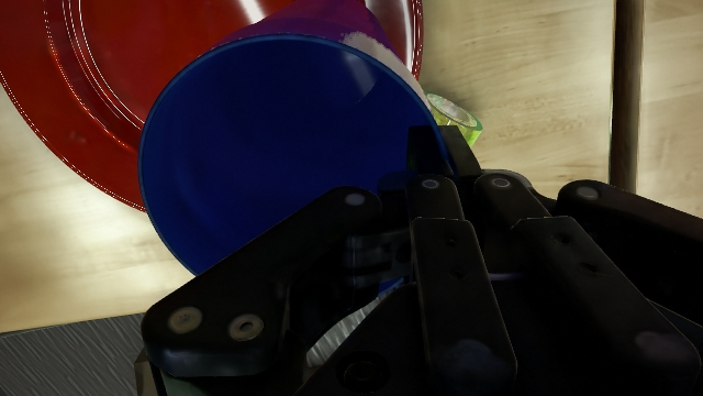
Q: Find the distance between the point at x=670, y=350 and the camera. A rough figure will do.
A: 7 cm.
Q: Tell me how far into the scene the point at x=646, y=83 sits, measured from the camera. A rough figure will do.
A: 34 cm.
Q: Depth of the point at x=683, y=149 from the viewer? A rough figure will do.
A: 37 cm.
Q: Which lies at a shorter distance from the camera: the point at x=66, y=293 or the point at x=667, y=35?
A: The point at x=667, y=35.
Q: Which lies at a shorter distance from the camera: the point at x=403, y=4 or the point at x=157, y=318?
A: The point at x=157, y=318.
